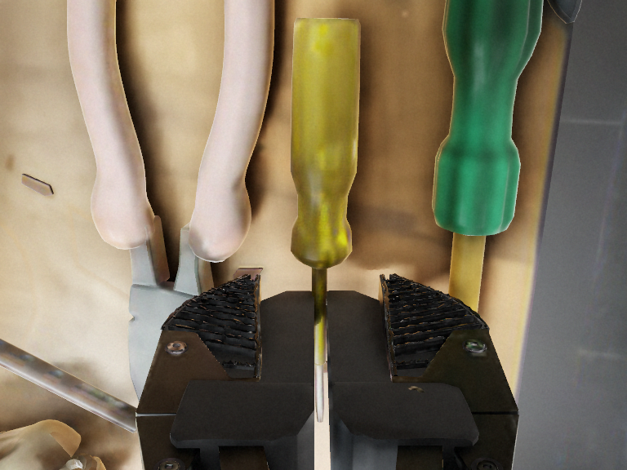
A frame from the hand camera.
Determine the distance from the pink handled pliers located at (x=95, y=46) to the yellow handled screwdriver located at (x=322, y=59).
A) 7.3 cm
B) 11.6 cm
A)
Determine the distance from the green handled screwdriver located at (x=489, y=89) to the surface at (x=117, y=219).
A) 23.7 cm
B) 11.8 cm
B)
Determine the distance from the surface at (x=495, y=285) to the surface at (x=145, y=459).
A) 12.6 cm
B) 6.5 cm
A)
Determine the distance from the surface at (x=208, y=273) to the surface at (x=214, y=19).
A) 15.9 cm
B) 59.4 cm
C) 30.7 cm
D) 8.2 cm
D)
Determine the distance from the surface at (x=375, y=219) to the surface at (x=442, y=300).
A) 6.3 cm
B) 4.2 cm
B)
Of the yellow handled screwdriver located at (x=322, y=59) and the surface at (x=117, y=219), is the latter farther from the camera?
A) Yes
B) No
A)
